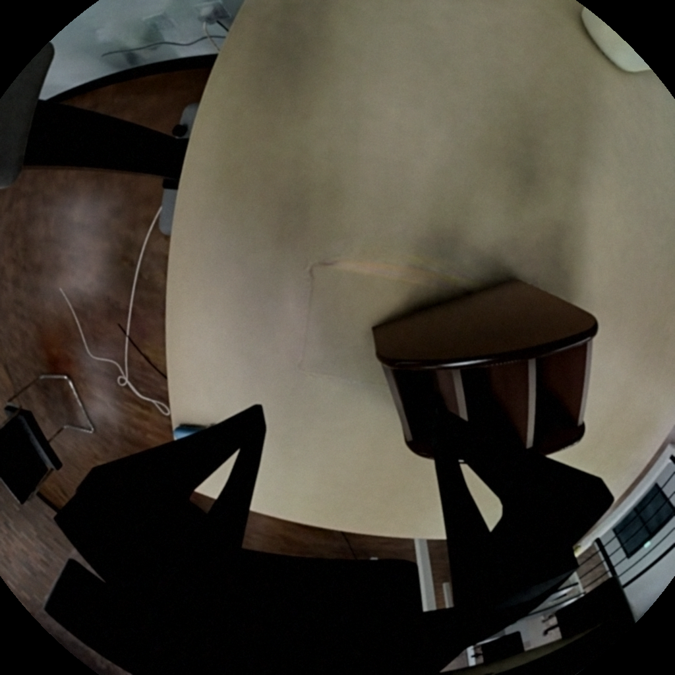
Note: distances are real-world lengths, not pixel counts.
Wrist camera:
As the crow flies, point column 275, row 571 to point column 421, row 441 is 228 mm.
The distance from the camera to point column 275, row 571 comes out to 31 mm.
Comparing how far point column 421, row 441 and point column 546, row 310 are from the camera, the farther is point column 421, row 441.
